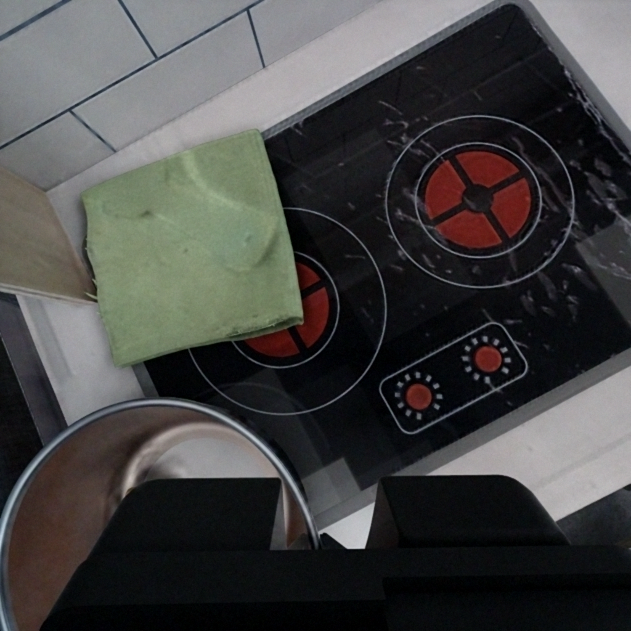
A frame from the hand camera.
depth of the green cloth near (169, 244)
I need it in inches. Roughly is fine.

7

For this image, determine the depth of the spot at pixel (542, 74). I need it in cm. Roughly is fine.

19

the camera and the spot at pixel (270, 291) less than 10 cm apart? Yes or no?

no

